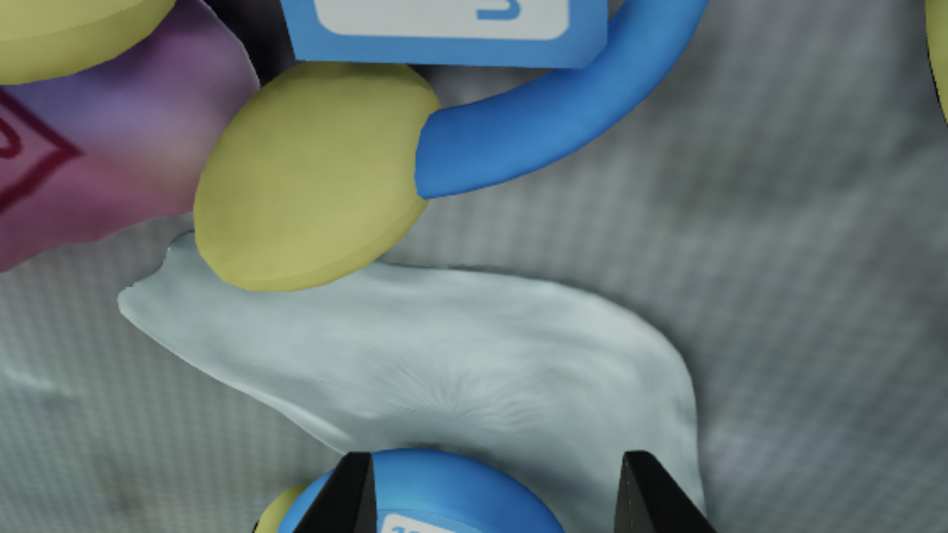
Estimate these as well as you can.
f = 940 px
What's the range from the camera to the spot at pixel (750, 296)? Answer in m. 0.193 m
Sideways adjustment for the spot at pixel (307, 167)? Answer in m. left: 0.027 m
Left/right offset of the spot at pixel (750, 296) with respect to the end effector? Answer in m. right: 0.055 m
